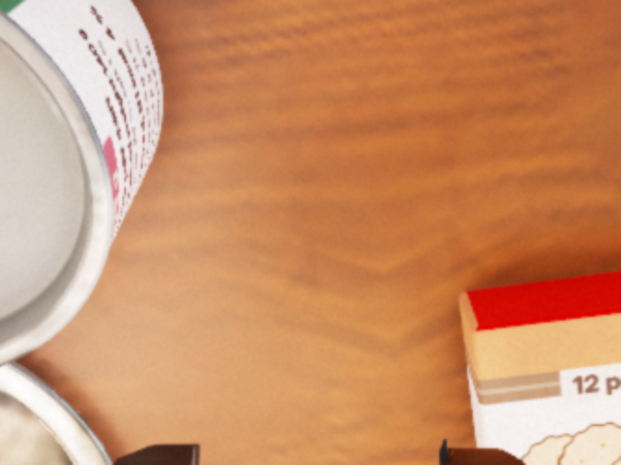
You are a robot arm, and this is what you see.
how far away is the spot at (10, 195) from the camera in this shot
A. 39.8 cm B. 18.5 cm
B
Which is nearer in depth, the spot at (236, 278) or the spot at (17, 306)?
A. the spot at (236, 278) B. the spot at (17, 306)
B
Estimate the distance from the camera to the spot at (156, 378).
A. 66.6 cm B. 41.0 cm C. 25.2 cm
C
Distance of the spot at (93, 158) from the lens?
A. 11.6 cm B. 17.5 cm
B
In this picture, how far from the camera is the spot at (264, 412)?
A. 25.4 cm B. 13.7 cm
A
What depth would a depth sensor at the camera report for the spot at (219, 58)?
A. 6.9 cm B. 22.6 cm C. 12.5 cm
B
